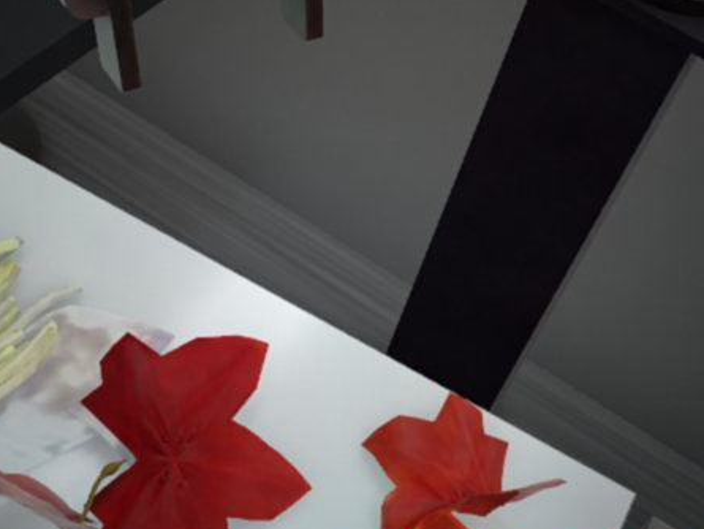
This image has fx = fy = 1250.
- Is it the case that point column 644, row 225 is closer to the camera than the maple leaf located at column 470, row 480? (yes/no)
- No.
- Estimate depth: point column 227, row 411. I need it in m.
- 0.60 m.
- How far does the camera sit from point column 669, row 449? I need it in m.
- 1.57 m.
